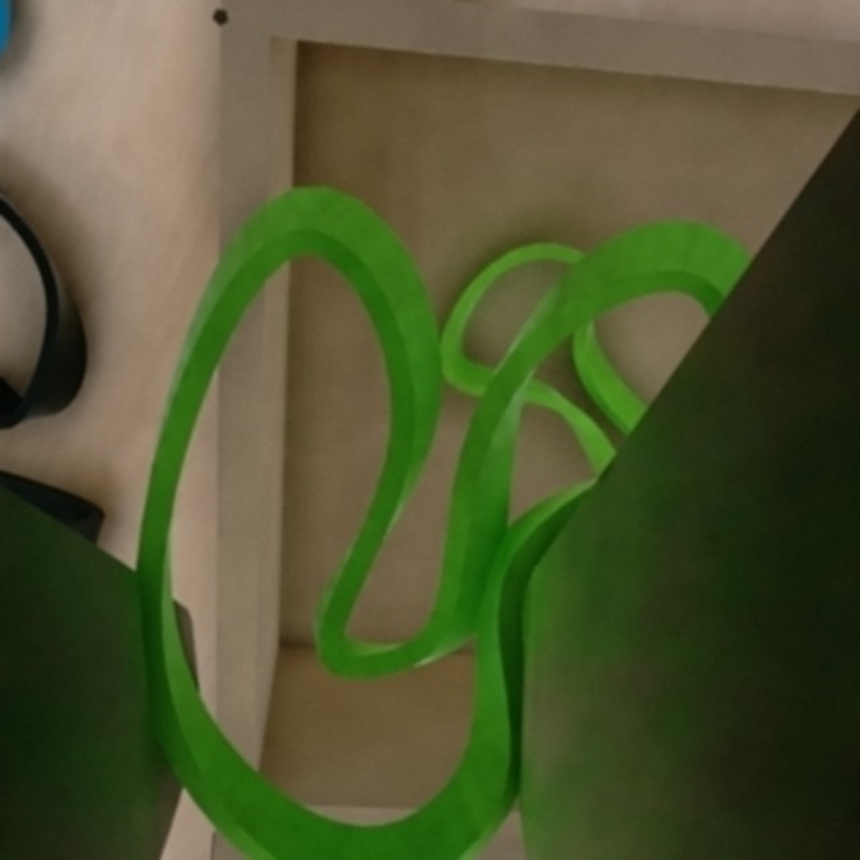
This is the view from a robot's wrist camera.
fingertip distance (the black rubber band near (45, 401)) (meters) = 0.086
